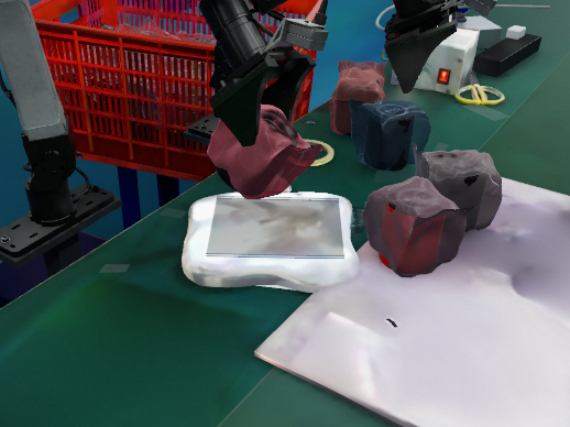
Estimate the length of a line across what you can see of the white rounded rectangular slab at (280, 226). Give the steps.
Real span ~ 19.3 cm
Edge pixels: (211, 225), (342, 227)
Span in pixels = sqrt((342 - 211)**2 + (227 - 225)**2) = 131 px
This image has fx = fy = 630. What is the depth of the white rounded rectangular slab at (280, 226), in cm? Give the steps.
Distance = focal length * real span / span in pixels = 630 * 19.3 / 131 = 92.8 cm
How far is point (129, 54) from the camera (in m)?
1.481
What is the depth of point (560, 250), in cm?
90.3
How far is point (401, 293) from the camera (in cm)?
83.1
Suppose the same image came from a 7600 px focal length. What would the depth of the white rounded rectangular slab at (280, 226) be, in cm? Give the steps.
Distance = focal length * real span / span in pixels = 7600 * 19.3 / 131 = 1119.7 cm
